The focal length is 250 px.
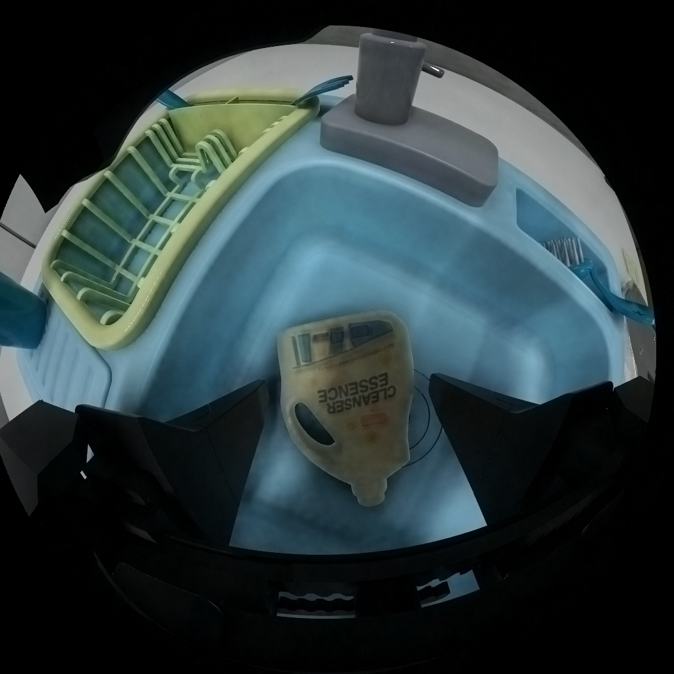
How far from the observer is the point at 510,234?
0.276 feet

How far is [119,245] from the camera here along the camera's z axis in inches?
5.40

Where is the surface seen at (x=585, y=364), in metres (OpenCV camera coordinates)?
(0.150, 0.017, 0.094)

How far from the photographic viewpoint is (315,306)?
13.4cm

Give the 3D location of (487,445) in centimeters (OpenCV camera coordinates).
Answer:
(5.0, 3.6, 6.6)

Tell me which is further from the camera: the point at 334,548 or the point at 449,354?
the point at 449,354

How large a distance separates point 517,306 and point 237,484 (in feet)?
0.525

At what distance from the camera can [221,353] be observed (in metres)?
0.110

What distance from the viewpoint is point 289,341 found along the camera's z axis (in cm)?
10.6

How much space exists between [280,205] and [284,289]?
0.048 meters

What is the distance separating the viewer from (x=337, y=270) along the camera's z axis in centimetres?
13.9

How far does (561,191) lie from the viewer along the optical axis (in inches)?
9.07

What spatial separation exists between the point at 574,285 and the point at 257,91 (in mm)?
221

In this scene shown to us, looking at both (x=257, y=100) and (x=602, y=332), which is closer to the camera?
(x=602, y=332)

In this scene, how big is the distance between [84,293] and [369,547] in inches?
7.78

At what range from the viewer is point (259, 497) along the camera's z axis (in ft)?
0.359
